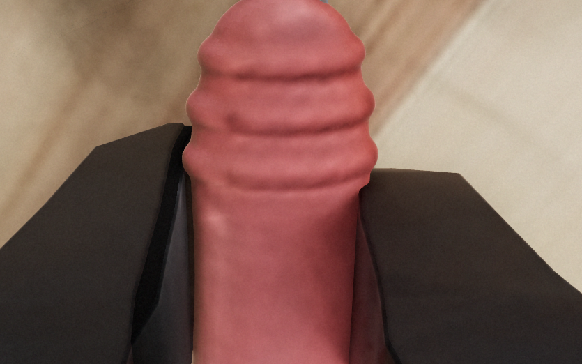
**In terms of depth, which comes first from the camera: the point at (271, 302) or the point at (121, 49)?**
The point at (271, 302)

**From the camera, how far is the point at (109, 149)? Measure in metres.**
0.083 metres

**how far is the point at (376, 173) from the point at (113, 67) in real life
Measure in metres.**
0.050 metres

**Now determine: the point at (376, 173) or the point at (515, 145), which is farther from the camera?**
The point at (515, 145)

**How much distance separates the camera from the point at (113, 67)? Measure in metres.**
0.116 metres

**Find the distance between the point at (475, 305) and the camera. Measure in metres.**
0.061 metres

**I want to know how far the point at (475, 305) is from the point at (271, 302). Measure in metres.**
0.028 metres

